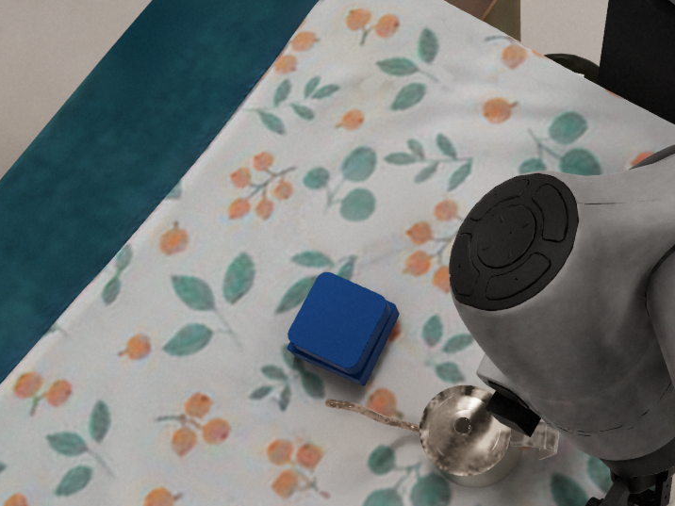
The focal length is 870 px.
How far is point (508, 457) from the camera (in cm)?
63.8
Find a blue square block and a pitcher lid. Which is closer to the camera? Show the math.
Blue square block: pixel (346, 331), depth ≈ 68.6 cm
Pitcher lid: pixel (476, 448), depth ≈ 61.2 cm
Comparison: 61.2 < 68.6
Answer: pitcher lid
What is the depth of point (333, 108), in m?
0.795
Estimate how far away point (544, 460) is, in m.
0.677
